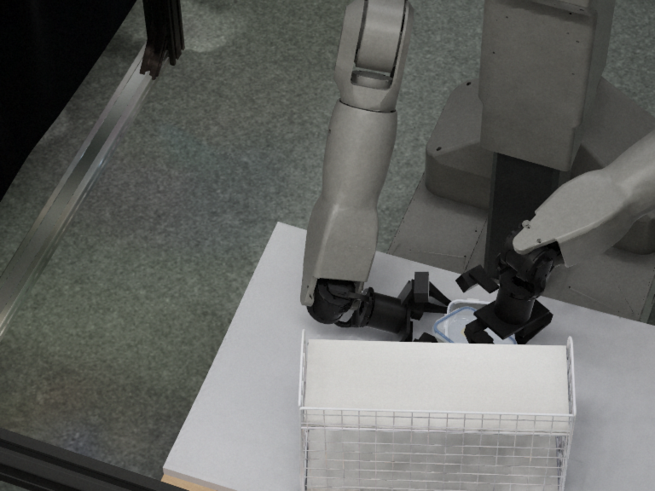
Question: Can you tell me which is farther away, the point at (x=174, y=178) or the point at (x=362, y=95)? Answer in a sentence.
Answer: The more distant is the point at (x=174, y=178).

Question: Looking at this photo, is the point at (x=428, y=113) or the point at (x=560, y=285) farther from where the picture was taken? Answer in a sentence.
Answer: The point at (x=428, y=113) lies farther out.

Question: What's the z-distance of the point at (x=168, y=266) from the camera? Tell me briefly.
Answer: Looks like 12.9 ft.

Question: Tell me the distance between the camera and the point at (x=177, y=153). Tell me briefly.
Answer: 13.5 ft.

